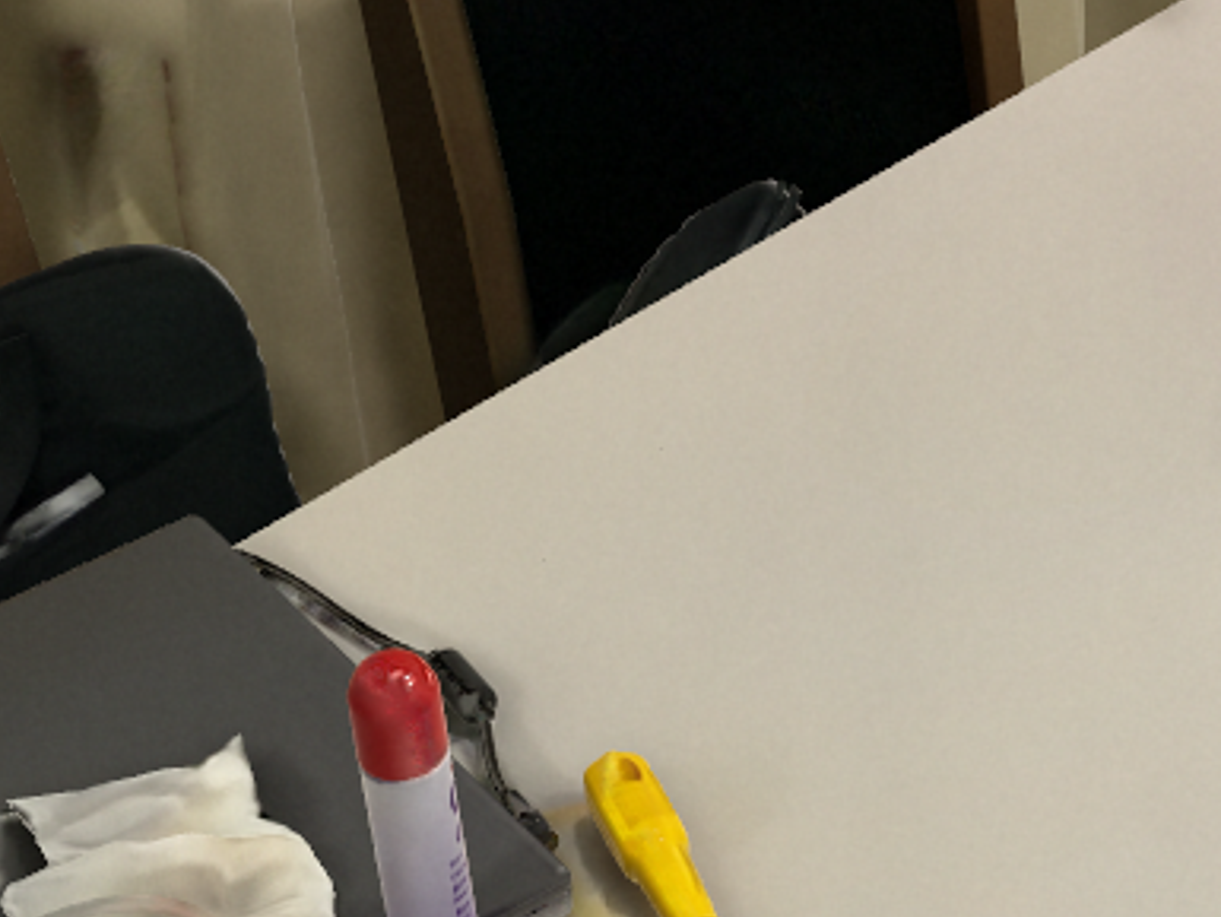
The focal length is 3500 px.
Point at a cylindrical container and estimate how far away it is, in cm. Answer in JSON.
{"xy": [413, 877], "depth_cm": 100.8}
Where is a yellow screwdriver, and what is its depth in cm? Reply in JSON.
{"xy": [645, 848], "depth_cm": 110.1}
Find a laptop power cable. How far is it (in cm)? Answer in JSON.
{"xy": [477, 702], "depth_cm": 117.6}
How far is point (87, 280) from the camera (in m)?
1.524
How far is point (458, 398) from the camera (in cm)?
166.7
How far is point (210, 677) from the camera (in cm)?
118.1
